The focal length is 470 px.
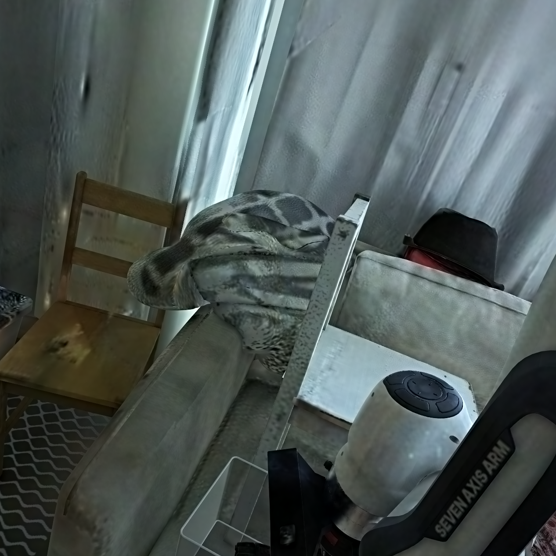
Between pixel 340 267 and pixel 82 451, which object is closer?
pixel 340 267

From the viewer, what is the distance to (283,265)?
913mm

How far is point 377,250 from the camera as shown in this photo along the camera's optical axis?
3.881 ft

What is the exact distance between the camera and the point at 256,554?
57.7cm

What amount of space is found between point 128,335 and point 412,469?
2.994 feet

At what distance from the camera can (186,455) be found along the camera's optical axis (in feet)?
2.391

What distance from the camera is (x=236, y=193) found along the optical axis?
145.4 cm

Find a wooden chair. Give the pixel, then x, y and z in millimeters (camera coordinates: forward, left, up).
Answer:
(76, 373), at (1009, 437, -207)

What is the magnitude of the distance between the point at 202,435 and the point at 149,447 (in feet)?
0.689

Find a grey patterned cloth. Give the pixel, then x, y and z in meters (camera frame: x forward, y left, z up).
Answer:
(260, 281), at (0.889, 0.034, -0.006)

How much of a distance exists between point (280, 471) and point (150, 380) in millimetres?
266

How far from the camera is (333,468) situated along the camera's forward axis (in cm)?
49.1

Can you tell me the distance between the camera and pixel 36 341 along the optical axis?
106.1cm

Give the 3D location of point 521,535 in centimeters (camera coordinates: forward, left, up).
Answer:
(27.8, -14.5, -15.3)

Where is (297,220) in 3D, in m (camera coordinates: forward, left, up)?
(0.999, -0.042, 0.124)

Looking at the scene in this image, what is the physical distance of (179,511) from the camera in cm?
76.6

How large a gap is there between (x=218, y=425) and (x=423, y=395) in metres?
0.626

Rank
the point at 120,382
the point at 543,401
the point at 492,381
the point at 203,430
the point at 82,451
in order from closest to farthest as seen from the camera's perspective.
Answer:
the point at 543,401
the point at 203,430
the point at 492,381
the point at 120,382
the point at 82,451

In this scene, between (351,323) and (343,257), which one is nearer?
(343,257)
